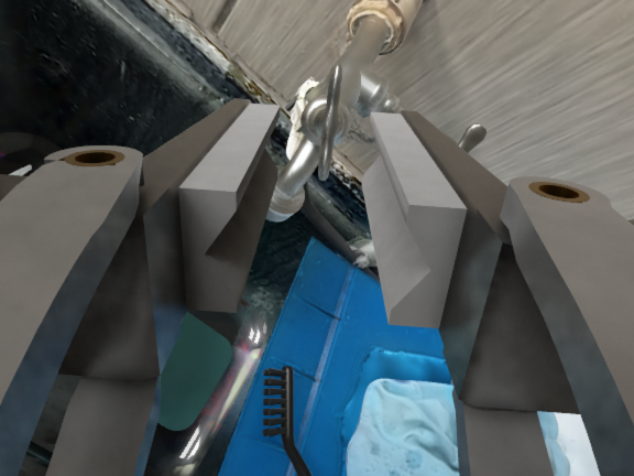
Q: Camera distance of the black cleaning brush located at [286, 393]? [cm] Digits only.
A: 28.3
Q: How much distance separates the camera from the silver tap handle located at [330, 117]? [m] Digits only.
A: 0.144
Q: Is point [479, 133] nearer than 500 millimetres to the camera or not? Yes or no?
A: Yes.
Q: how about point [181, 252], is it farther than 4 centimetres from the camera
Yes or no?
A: Yes.
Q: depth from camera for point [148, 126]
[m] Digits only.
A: 0.447
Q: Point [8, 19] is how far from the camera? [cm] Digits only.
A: 39.8
